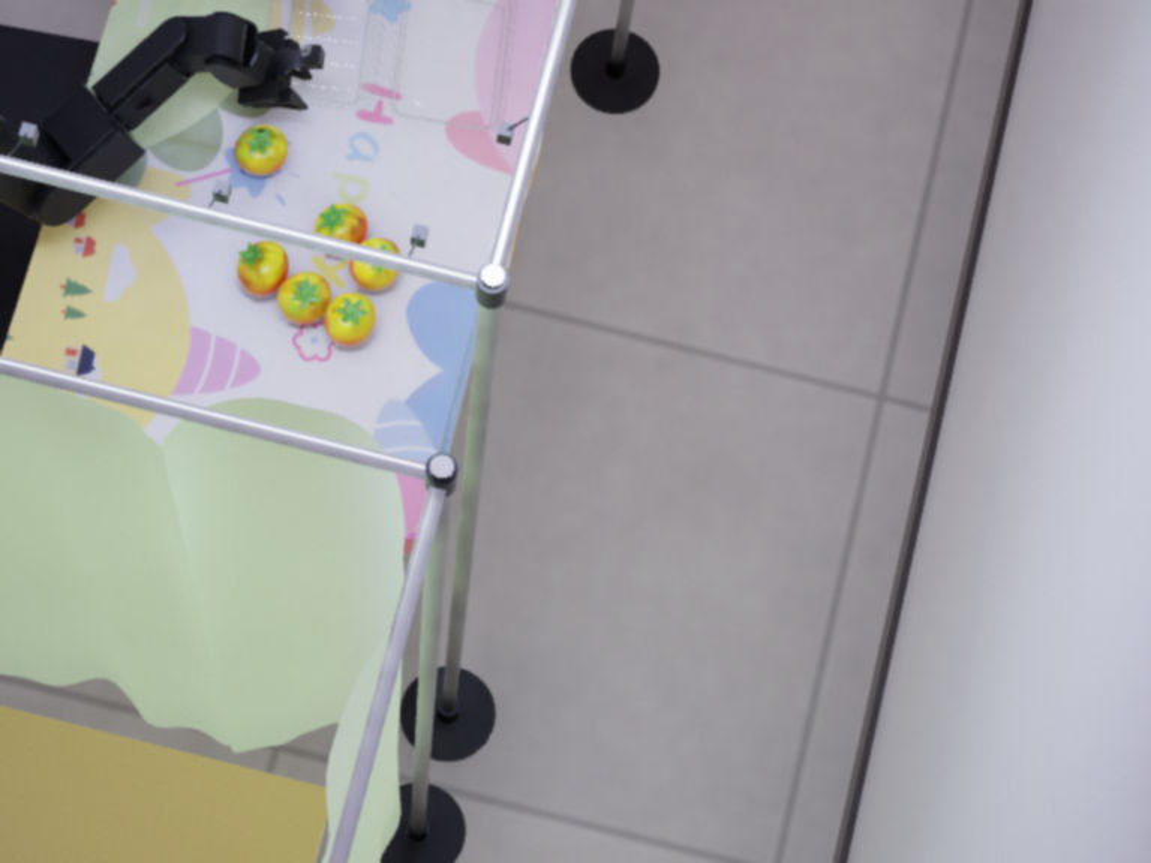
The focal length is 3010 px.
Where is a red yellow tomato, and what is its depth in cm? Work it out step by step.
Location: (270, 264)
Endpoints: (263, 241), (263, 296)
Apparent size = 296 - 241 = 55 px
Physical size ≈ 7.4 cm
Distance from the camera = focal length × physical size / apparent size = 3010 × 7.4 / 55 = 405.0 cm
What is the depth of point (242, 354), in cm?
409.8
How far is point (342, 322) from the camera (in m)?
4.055
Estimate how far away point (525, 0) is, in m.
4.276
